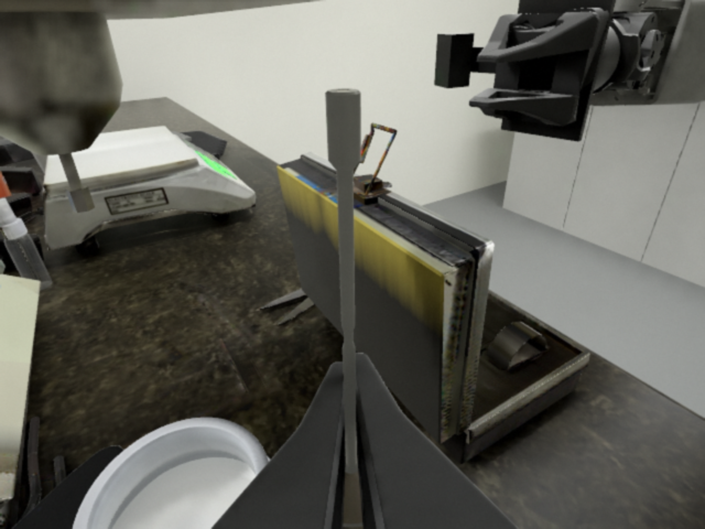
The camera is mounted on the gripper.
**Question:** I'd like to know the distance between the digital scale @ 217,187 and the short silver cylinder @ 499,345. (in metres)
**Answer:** 0.464 metres.

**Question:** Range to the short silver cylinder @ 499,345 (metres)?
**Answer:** 0.320 metres.

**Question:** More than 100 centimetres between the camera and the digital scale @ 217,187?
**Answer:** Nope.

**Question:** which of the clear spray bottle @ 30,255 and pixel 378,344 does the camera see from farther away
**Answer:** The clear spray bottle @ 30,255.

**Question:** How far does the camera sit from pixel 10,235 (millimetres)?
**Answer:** 457 millimetres.

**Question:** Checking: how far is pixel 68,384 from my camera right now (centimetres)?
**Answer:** 36.3 centimetres.

